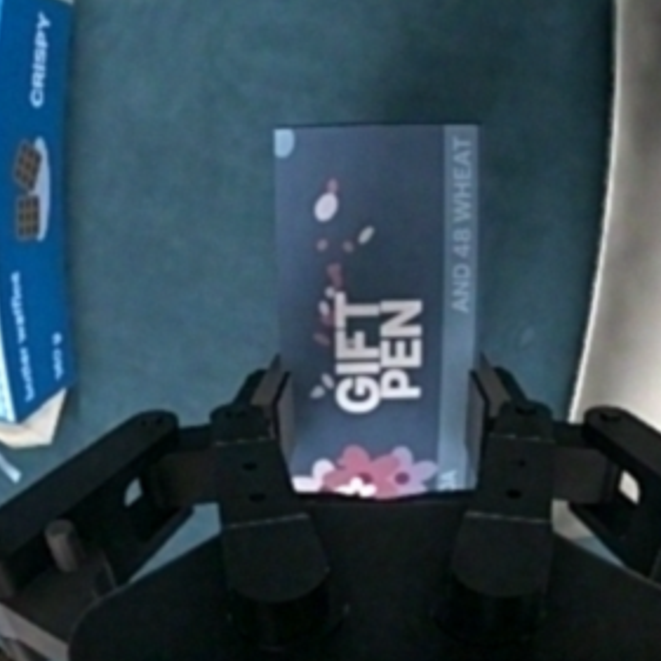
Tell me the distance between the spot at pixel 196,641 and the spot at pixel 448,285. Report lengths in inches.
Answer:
3.9 in.
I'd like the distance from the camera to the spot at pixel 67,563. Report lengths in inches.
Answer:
2.8 in.
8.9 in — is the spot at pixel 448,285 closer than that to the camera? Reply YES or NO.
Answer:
YES.
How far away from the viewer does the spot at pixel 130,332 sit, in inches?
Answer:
10.5 in.
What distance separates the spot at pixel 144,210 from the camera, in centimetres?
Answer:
24.4 cm.
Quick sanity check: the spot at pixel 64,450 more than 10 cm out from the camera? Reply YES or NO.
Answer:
YES.
